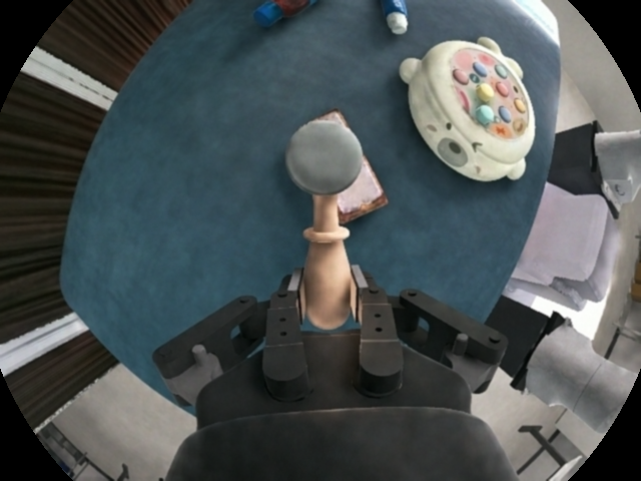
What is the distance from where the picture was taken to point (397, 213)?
27.0 cm

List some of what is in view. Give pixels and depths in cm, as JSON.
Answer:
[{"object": "mallet", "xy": [327, 272], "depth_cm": 13.1}]

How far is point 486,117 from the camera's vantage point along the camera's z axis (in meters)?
0.201

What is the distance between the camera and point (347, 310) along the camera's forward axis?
0.464ft

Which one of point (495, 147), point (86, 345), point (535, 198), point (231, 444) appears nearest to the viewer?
point (231, 444)

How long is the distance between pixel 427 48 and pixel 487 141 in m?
0.176

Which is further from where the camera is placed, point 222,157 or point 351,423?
point 222,157

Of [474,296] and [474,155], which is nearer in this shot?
[474,155]

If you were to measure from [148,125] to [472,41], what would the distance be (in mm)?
537

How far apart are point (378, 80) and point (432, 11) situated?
8.61 inches

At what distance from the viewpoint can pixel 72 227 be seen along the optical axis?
0.266 m

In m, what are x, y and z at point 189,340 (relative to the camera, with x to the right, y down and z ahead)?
(-0.050, 0.038, 0.076)

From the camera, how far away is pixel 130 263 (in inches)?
10.74

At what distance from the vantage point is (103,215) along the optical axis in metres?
0.266

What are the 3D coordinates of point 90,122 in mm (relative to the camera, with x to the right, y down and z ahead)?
(-489, -250, 289)

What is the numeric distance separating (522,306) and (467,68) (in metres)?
0.468

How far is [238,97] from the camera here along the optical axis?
0.835ft

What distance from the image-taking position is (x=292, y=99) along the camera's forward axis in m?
0.256
